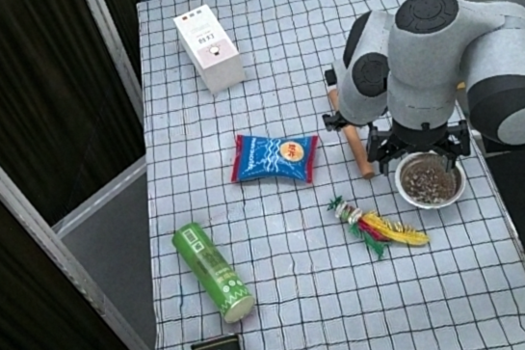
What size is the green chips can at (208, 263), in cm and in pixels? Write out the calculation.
Physical size ≈ 20.2 cm
Endpoints: (185, 229), (244, 316)
Apparent size = sqrt((244 - 185)^2 + (316 - 229)^2) = 105 px
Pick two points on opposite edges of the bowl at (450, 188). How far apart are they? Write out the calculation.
Physical size ≈ 13.4 cm
Endpoints: (397, 166), (462, 194)
Apparent size = sqrt((462 - 397)^2 + (194 - 166)^2) = 71 px
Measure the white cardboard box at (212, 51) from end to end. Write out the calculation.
Physical size ≈ 22.1 cm
Endpoints: (188, 11), (232, 85)
Apparent size = sqrt((232 - 188)^2 + (85 - 11)^2) = 86 px
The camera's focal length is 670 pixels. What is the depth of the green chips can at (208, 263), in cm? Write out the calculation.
Depth = focal length * physical size / apparent size = 670 * 20.2 / 105 = 128.9 cm
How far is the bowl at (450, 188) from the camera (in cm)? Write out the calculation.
Depth = focal length * physical size / apparent size = 670 * 13.4 / 71 = 126.5 cm
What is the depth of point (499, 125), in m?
0.729
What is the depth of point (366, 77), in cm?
106.4
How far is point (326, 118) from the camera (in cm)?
129.9
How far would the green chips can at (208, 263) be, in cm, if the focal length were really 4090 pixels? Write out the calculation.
Depth = focal length * physical size / apparent size = 4090 * 20.2 / 105 = 786.8 cm
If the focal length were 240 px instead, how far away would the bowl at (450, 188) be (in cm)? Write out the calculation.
Depth = focal length * physical size / apparent size = 240 * 13.4 / 71 = 45.3 cm
